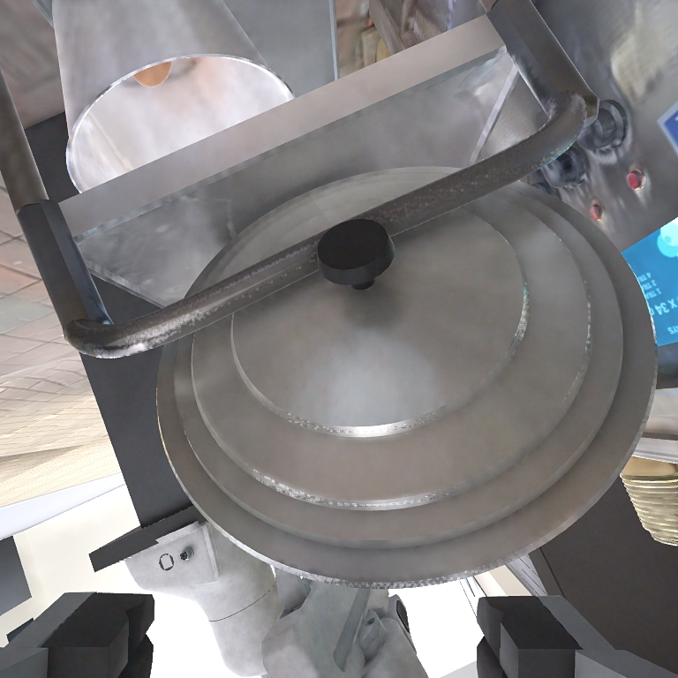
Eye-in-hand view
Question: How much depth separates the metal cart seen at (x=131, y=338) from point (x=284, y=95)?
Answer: Close to 10.2 inches.

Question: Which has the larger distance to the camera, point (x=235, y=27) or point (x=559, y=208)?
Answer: The more distant is point (x=235, y=27).

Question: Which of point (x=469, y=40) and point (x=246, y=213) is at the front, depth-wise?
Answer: Point (x=469, y=40) is in front.

